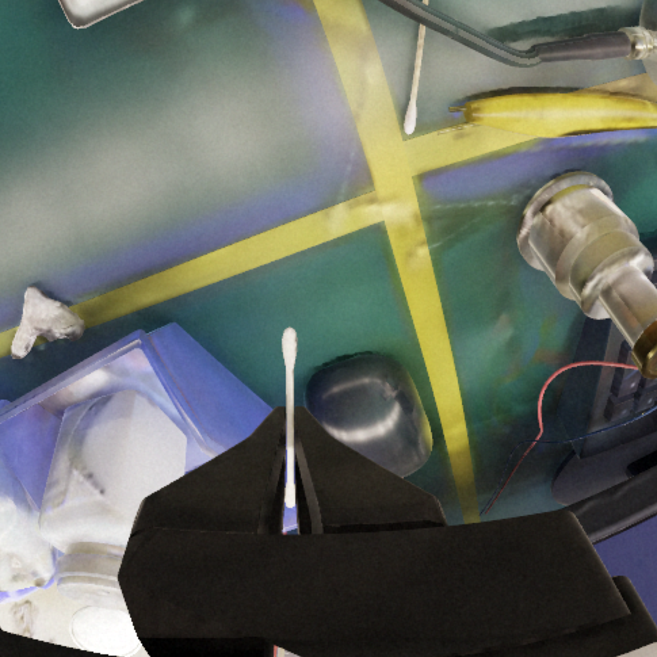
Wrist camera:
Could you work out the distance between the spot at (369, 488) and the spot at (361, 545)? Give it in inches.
0.6in.
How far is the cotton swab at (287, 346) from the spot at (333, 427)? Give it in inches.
4.5in.
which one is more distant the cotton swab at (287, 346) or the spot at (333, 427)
The spot at (333, 427).
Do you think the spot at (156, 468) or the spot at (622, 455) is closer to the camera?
The spot at (156, 468).
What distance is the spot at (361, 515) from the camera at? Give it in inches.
2.8in.
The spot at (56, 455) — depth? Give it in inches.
8.5in.
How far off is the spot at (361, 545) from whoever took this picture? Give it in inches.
2.7in.
